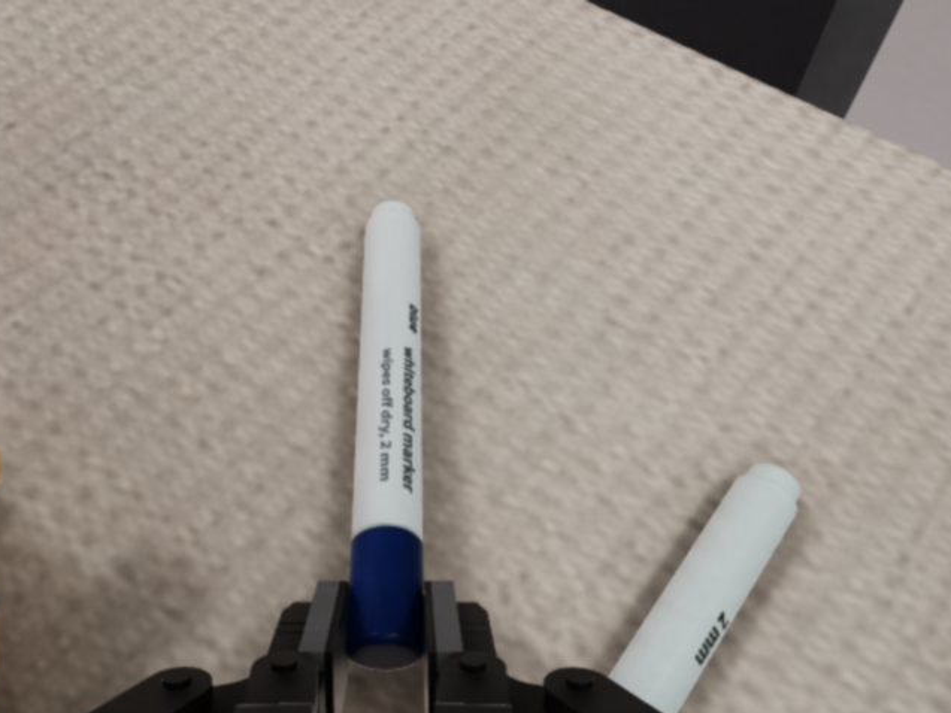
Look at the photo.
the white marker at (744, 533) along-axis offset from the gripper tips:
2.3 centimeters
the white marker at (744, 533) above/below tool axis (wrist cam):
up: 1.5 centimeters
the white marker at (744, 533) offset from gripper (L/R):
right: 8.6 centimeters
